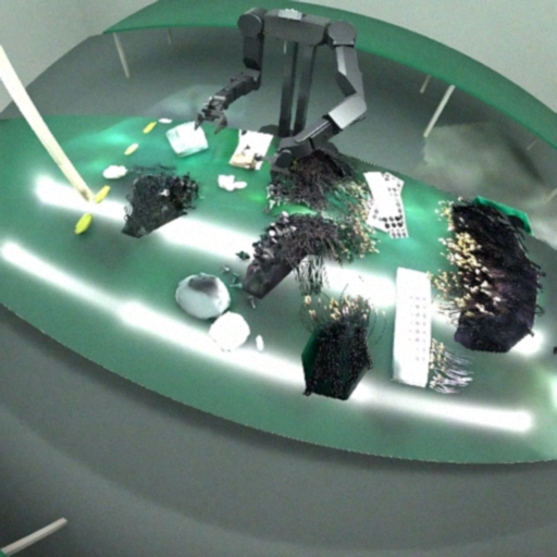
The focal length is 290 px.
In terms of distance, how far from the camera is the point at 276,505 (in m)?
1.31

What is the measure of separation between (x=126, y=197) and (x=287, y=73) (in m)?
1.00

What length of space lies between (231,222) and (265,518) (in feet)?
5.33

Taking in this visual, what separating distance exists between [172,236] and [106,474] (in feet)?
5.11

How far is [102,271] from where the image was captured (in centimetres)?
97.9

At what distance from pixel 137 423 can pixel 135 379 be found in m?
0.86

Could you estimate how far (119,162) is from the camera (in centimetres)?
117.8

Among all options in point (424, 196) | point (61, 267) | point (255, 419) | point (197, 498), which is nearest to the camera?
point (255, 419)

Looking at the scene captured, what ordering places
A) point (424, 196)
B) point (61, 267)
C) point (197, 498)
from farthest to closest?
point (197, 498), point (424, 196), point (61, 267)

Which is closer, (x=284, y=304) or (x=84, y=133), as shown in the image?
(x=284, y=304)

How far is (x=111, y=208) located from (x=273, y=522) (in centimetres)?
187.6

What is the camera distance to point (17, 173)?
1160mm

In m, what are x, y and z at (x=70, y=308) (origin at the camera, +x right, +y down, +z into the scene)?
(-0.812, 0.117, 0.916)

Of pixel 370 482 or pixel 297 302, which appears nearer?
pixel 297 302

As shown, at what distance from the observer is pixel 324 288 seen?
100.3cm

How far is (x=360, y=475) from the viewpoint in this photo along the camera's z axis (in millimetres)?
1388

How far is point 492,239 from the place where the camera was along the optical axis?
3.452ft

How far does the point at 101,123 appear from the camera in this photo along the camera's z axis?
1.29 m

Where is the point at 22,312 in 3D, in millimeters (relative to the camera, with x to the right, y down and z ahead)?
(-1101, 147, 888)

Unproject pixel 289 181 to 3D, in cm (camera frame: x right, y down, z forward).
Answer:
(4.8, -41.0, 116.7)

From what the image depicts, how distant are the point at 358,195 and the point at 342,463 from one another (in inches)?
57.50

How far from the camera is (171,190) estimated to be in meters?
1.10
